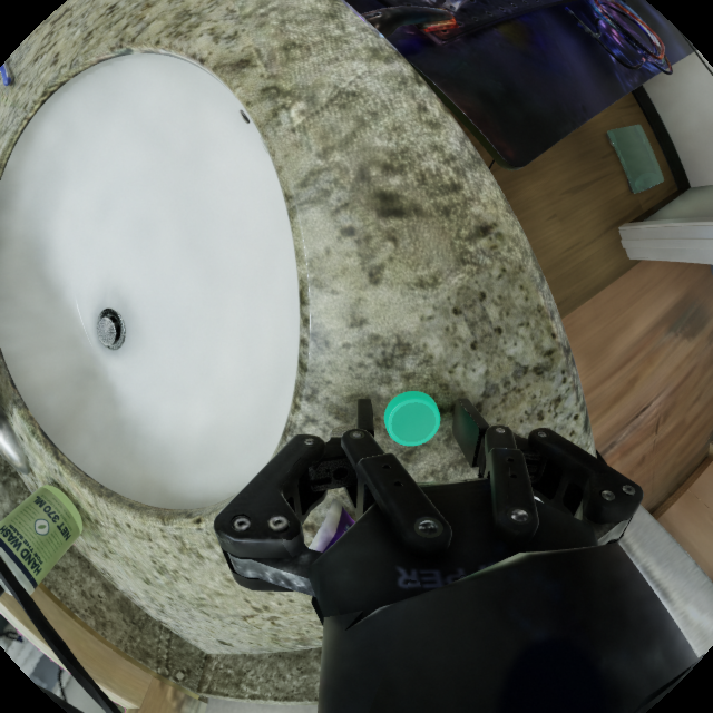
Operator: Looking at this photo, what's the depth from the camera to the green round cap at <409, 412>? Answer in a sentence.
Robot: The distance between the lens and the green round cap at <409, 412> is 16.5 cm.
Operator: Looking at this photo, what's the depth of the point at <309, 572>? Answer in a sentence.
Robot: The distance between the lens and the point at <309, 572> is 6.5 cm.
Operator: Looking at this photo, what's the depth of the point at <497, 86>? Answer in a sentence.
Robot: The distance between the lens and the point at <497, 86> is 21.4 cm.
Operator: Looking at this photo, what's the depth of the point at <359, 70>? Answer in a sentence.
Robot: The distance between the lens and the point at <359, 70> is 12.5 cm.
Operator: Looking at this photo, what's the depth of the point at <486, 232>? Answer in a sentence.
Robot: The distance between the lens and the point at <486, 232> is 14.9 cm.
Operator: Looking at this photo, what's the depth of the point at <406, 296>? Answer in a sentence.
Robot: The distance between the lens and the point at <406, 296> is 15.9 cm.
